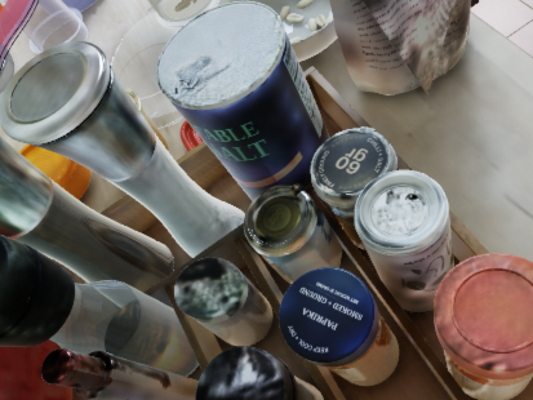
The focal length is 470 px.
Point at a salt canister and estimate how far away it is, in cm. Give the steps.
Pixel: (283, 116)
Opposite edges: (215, 155), (312, 95)
Span in the image = √((312 − 215)² + (155 − 95)²) = 114 px
Actual span ≈ 7.9 cm
Depth = focal length × actual span / span in the image = 470 × 7.9 / 114 = 32.6 cm
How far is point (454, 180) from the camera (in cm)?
38.1
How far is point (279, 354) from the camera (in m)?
0.35
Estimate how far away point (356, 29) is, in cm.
36.2
